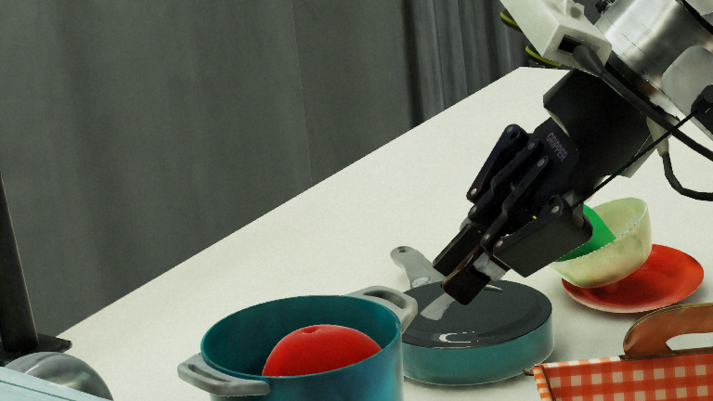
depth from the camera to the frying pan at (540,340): 1.08 m
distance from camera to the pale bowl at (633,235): 1.15 m
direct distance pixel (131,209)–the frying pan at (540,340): 1.12 m
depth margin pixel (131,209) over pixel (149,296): 0.86 m
